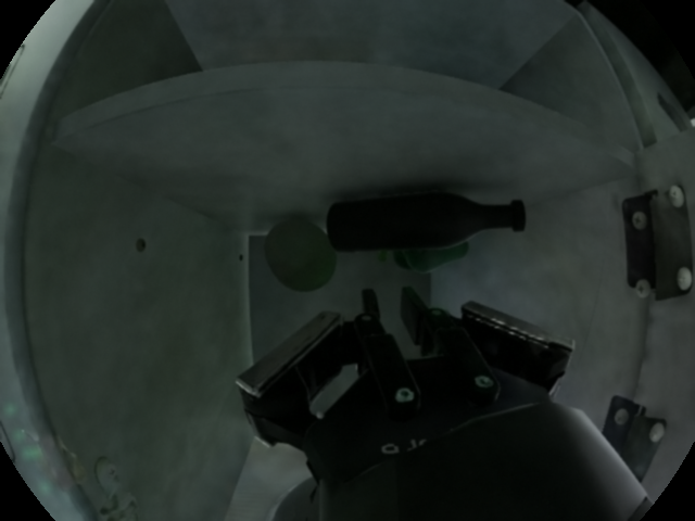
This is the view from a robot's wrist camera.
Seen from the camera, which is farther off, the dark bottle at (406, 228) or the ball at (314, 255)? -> the ball
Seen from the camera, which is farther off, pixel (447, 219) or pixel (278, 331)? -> pixel (278, 331)
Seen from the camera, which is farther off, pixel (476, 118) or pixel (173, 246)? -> pixel (173, 246)
